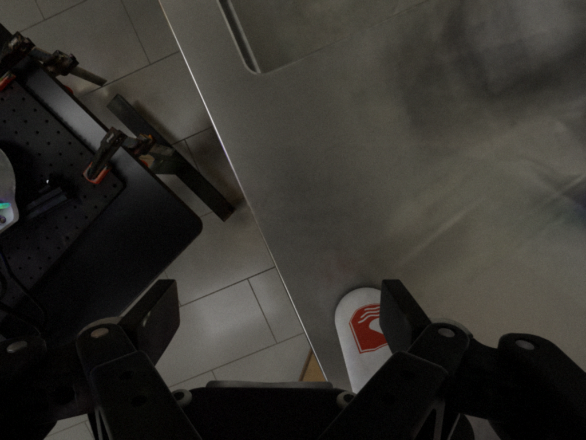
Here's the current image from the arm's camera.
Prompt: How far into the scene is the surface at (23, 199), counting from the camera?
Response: 58.1 cm.

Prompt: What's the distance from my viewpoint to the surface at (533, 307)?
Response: 48.2 cm.

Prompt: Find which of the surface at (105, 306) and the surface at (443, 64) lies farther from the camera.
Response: The surface at (105, 306).

